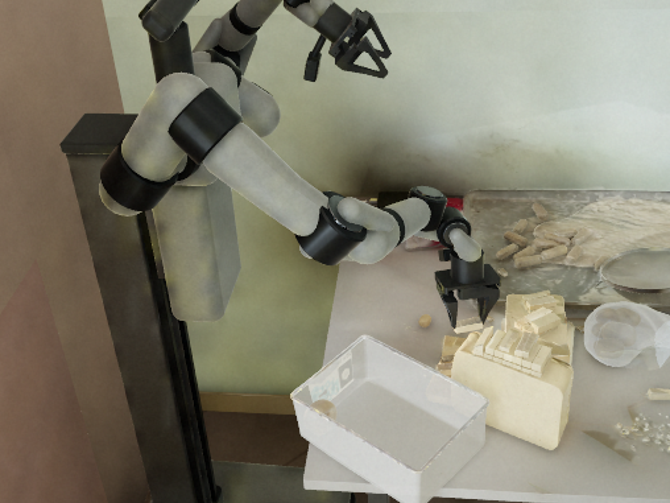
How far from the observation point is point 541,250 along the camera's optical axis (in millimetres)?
1871

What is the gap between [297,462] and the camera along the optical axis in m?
2.399

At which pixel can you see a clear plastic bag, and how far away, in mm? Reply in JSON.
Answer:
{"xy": [628, 337], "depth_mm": 1547}

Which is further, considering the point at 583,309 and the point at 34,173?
the point at 583,309

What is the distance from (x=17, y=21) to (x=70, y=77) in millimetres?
234

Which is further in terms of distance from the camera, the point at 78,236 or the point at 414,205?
the point at 78,236

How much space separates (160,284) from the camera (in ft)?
4.914

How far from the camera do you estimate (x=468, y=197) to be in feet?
6.672

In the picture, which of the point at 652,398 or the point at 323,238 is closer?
the point at 323,238

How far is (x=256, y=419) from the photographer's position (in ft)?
8.328

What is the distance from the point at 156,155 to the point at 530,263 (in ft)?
3.070

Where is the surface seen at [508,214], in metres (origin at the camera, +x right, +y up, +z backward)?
(0.397, 0.085, -1.992)

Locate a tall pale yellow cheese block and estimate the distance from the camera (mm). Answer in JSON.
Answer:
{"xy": [515, 411], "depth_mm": 1419}

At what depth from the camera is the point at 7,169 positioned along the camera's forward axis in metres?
1.463

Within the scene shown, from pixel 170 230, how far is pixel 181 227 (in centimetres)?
1.9

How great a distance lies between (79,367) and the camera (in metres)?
1.797

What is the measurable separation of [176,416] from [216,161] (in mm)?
716

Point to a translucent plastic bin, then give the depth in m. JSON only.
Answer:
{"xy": [427, 436], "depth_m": 1.452}

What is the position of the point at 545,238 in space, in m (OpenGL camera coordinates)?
(0.453, 0.029, -1.879)

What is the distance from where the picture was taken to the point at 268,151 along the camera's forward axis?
3.773 ft
